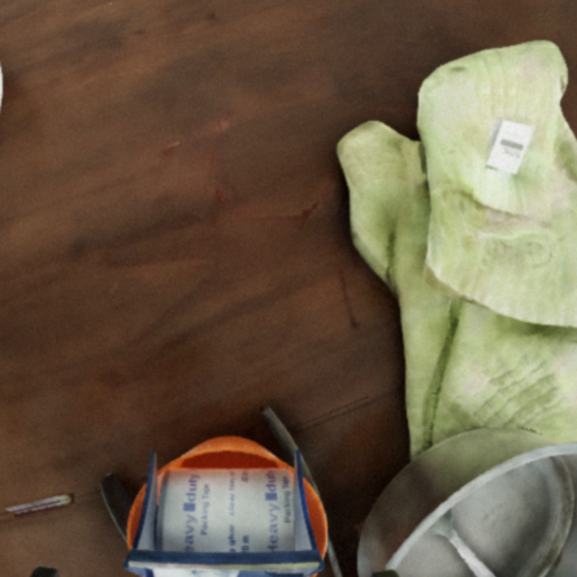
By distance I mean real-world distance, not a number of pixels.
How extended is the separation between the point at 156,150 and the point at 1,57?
137mm

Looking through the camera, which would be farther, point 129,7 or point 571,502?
point 129,7

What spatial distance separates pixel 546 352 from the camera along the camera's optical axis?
9.65 inches

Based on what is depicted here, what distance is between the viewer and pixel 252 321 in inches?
10.77

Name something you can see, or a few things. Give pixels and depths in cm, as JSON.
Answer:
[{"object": "yellow green cloth", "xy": [550, 254], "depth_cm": 23.1}]

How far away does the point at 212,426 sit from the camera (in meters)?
0.265

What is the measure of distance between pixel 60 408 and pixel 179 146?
0.167 meters

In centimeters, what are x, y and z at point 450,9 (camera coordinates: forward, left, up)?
(31.3, -12.4, 19.6)

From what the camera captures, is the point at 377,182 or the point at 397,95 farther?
the point at 397,95

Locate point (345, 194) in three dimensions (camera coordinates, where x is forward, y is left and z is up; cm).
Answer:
(28.7, -3.3, 5.4)

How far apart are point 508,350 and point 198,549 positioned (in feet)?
0.579

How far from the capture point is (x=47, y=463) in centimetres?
25.2

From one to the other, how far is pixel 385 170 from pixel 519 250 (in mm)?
85

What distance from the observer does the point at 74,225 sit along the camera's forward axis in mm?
268

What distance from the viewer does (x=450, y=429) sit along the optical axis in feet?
0.840

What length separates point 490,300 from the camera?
8.93 inches

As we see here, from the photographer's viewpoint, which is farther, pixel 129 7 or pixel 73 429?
pixel 129 7

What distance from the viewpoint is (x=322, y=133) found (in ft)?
0.953
